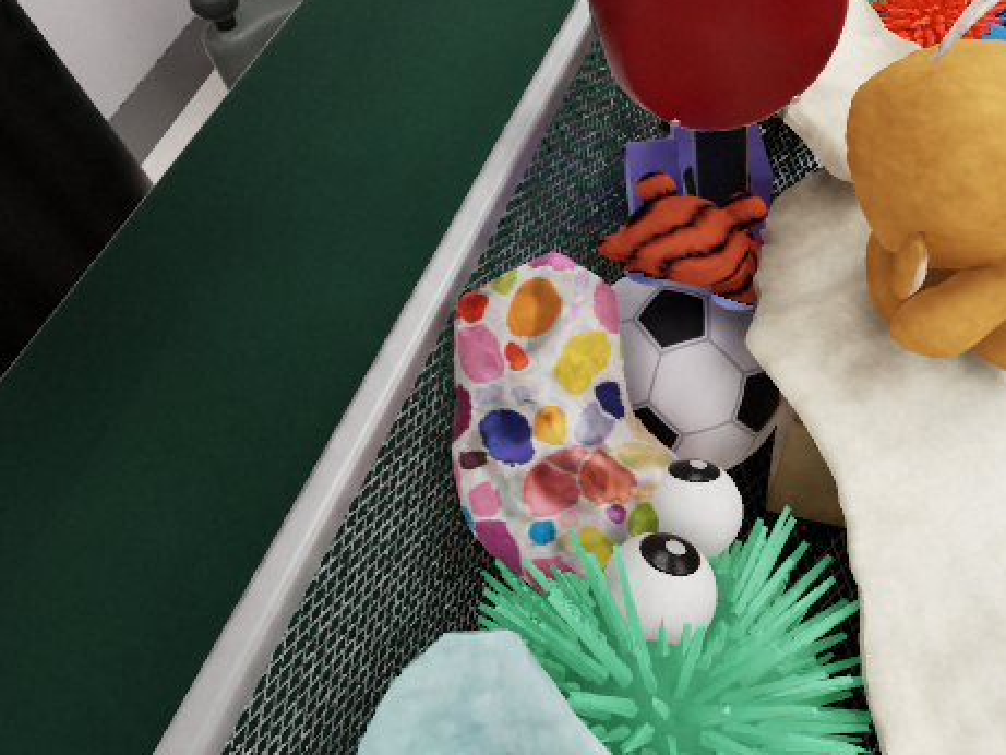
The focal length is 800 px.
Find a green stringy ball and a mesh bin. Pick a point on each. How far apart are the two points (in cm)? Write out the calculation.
Green stringy ball: pixel (688, 675), depth ≈ 14.0 cm
Mesh bin: pixel (223, 677), depth ≈ 13.9 cm
Offset in the image plane ≈ 8.2 cm
Depth offset = 14.0 − 13.9 = 0.1 cm
Straight-line distance = √(offset in the image plane² + depth offset²) = √(8.2² + 0.1²) = 8.2 cm
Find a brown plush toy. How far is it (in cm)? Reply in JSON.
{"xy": [937, 206], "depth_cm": 12.9}
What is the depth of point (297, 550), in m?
0.151
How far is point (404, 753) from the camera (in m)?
0.139
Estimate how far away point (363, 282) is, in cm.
28.7
